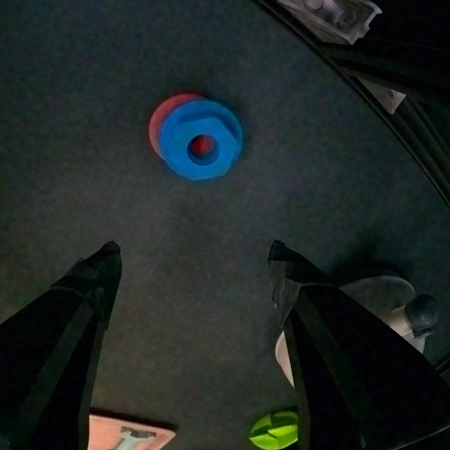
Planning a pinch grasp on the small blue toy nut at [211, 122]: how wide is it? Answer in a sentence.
It's about 0.034 metres across.
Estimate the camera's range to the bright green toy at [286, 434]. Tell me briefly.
Somewhere near 0.291 metres.
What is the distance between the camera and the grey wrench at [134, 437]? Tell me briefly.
Approximately 0.325 metres.
